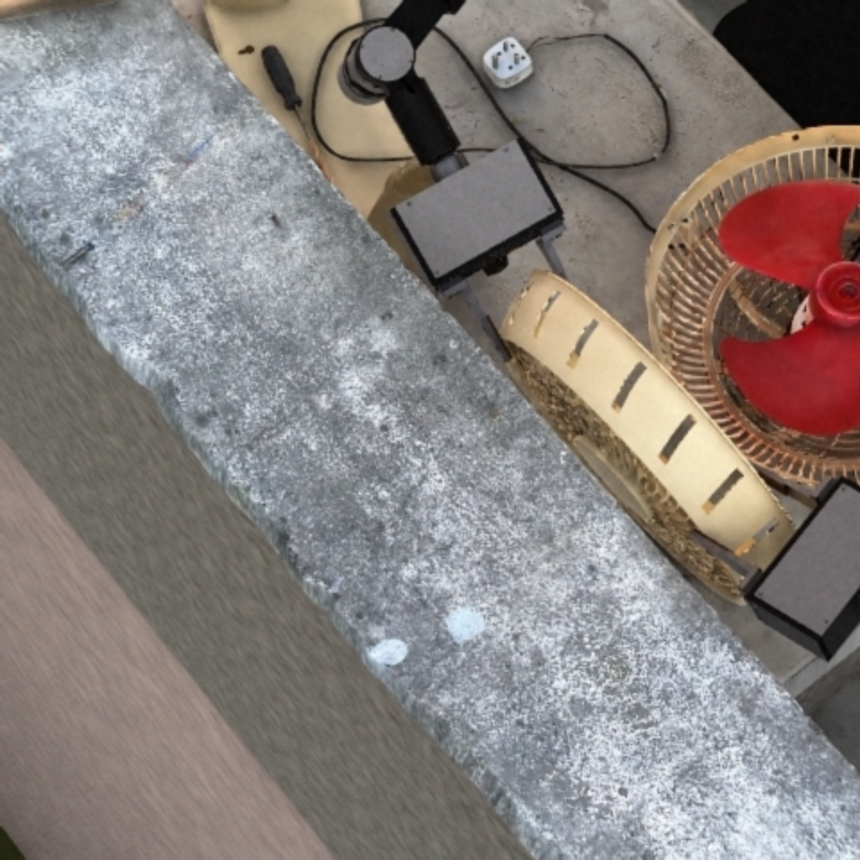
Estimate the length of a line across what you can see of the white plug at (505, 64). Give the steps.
Actual span ~ 4.7 cm
Edge pixels: (489, 77), (524, 50)
Span in pixels = sqrt((524 - 489)**2 + (77 - 50)**2) = 44 px
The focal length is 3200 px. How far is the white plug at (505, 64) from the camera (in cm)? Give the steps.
Distance from the camera = focal length * actual span / span in pixels = 3200 * 4.7 / 44 = 341.8 cm
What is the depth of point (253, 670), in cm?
324.7
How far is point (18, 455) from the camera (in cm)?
375.4
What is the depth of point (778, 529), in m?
2.881
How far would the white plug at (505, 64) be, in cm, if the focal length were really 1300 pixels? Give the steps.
Distance from the camera = focal length * actual span / span in pixels = 1300 * 4.7 / 44 = 138.9 cm
